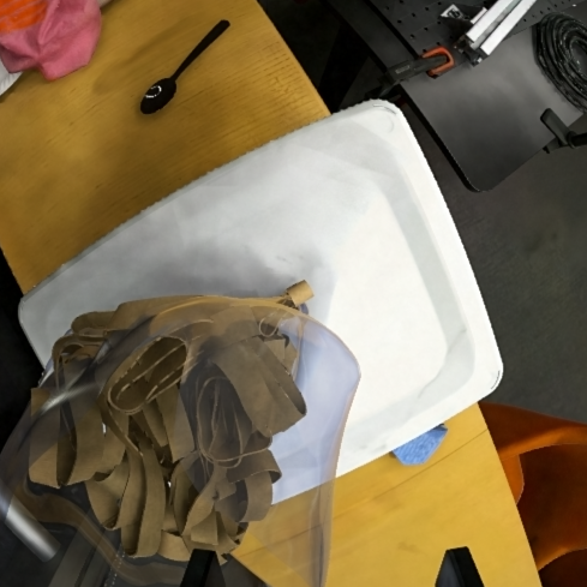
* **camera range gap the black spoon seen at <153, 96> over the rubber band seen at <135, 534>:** 9.4 inches
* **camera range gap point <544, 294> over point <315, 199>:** 37.8 inches
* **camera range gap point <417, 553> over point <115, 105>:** 5.6 inches
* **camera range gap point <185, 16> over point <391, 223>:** 3.7 inches
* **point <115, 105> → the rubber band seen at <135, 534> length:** 17.3 inches
